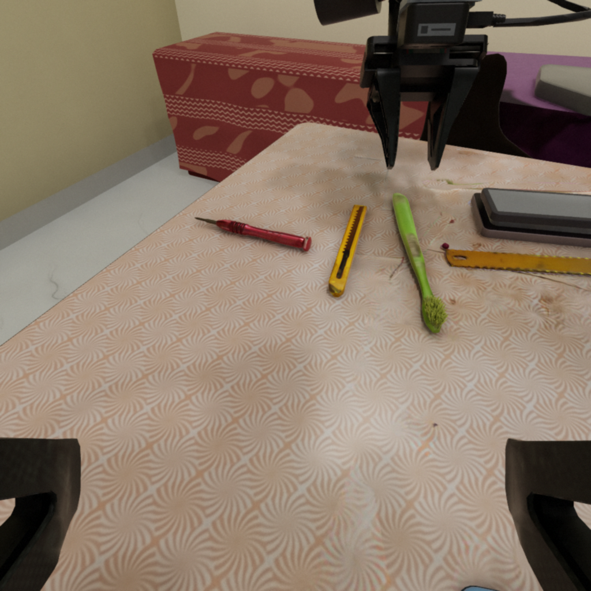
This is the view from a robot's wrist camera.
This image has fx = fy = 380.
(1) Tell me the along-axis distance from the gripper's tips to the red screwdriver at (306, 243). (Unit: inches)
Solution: About 10.0 inches.
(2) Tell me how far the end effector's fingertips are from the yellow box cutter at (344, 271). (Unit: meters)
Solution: approx 0.238 meters
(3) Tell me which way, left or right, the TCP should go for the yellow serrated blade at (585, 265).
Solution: Right for the yellow serrated blade at (585, 265).
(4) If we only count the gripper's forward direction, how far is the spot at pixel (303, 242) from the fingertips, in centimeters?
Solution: About 25.4 centimeters, forward only.
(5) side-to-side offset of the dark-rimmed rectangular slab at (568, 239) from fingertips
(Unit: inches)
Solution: Roughly 9.7 inches to the right for the dark-rimmed rectangular slab at (568, 239).
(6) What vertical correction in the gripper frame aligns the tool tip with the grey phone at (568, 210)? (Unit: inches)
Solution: The gripper's vertical error to the grey phone at (568, 210), expressed in its own frame, is 4.5 inches up.
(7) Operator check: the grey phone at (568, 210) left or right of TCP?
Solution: Right, no doubt.
